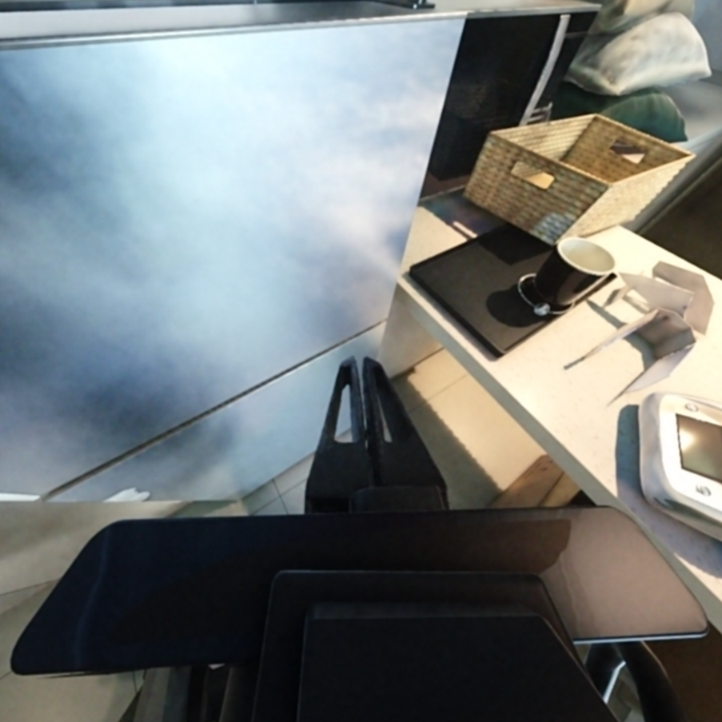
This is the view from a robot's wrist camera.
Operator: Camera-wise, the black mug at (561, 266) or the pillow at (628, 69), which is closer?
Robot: the black mug
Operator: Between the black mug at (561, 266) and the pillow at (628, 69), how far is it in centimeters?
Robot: 80.4 centimetres
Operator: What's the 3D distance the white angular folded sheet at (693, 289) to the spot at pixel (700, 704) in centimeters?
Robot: 90.3 centimetres
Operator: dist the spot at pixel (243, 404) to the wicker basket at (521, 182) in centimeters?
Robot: 71.4 centimetres
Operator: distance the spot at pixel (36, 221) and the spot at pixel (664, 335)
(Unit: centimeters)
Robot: 77.6 centimetres
